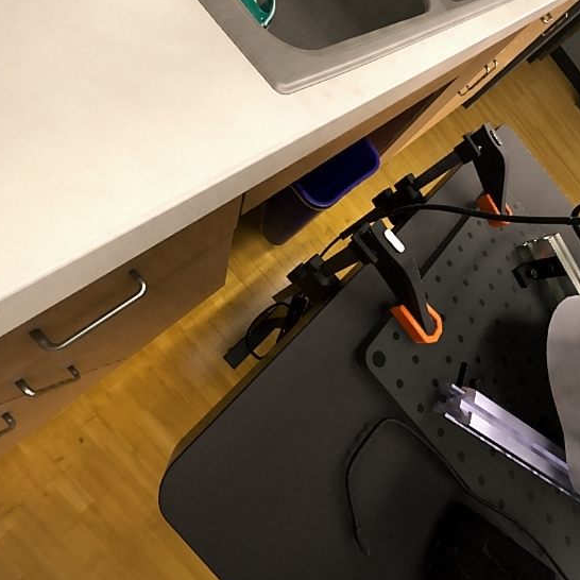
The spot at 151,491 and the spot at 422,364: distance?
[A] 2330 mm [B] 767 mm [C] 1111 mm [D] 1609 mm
C
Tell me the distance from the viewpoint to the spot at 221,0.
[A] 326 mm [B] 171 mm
B
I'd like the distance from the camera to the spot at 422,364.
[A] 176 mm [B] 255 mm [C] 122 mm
A
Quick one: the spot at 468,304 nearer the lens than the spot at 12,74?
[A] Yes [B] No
B
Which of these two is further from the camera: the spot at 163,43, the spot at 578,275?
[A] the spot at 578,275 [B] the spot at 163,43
A
